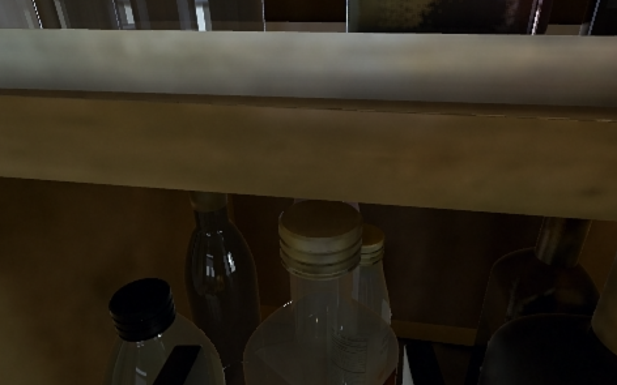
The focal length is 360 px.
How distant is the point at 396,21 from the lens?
0.250 ft

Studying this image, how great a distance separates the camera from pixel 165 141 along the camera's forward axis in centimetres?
7.8

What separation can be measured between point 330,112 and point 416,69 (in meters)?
0.02

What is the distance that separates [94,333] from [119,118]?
0.19m

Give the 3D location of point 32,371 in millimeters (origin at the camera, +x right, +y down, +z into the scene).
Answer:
(-131, 85, 185)

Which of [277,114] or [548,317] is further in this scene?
[548,317]

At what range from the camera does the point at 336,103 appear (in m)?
0.07

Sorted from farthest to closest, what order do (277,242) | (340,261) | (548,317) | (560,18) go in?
(277,242)
(560,18)
(548,317)
(340,261)

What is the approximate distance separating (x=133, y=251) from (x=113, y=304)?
2.32 inches

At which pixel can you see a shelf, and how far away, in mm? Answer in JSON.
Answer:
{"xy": [459, 58], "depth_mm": 64}

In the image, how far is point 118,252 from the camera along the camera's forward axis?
0.24m

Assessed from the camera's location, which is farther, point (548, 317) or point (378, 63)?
point (548, 317)

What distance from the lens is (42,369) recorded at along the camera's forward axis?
19.0 cm

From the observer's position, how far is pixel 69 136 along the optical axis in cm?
8.2

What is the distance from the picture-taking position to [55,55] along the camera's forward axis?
0.259 ft

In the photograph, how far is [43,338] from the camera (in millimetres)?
190

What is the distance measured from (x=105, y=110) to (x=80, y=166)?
0.64 inches

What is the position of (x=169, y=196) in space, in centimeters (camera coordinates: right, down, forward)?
(-10.5, 0.3, 28.5)
